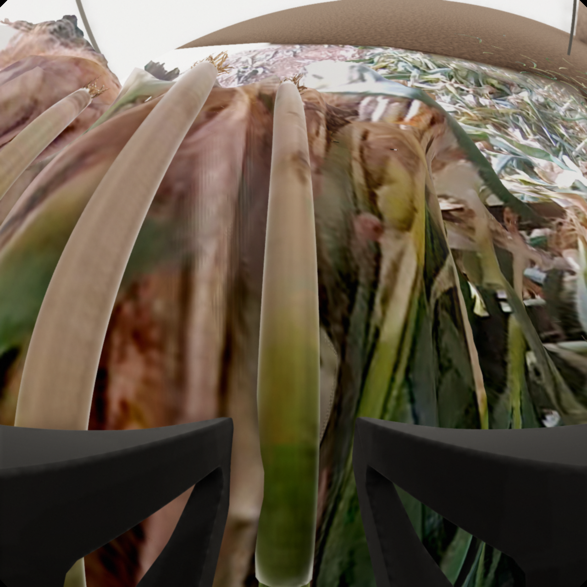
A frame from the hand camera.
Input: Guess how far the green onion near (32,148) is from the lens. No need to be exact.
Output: 9 centimeters
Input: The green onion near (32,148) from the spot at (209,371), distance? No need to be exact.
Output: 15 centimeters
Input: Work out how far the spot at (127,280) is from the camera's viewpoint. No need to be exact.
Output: 8 centimeters
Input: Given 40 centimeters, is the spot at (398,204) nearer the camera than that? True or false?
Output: true
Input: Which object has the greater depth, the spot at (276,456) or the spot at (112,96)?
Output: the spot at (112,96)
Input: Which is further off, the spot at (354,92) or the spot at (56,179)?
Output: the spot at (354,92)
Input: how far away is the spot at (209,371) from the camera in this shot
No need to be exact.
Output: 7 centimeters
